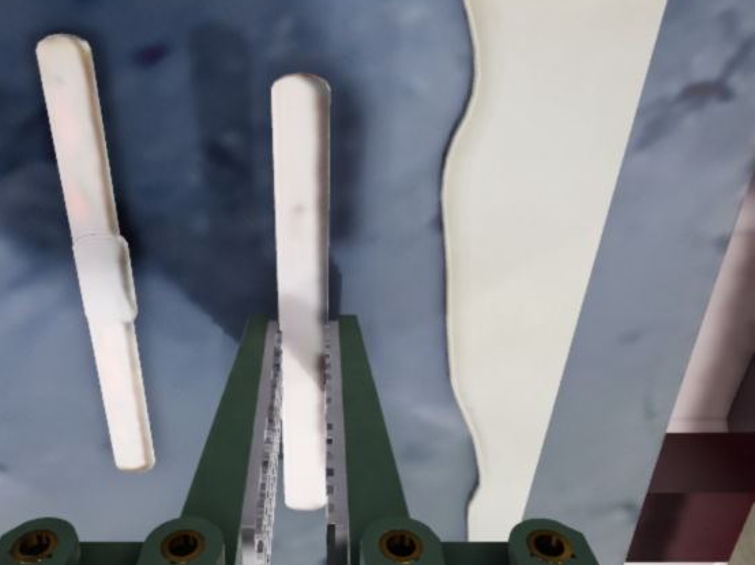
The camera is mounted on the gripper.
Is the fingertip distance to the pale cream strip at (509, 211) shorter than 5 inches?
yes

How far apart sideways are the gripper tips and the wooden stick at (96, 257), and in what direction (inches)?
left: 2.0 inches

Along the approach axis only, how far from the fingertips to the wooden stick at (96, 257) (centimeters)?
1.1 centimeters

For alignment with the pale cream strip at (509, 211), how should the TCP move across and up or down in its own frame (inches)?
right: 1.9 inches, up: 1.4 inches

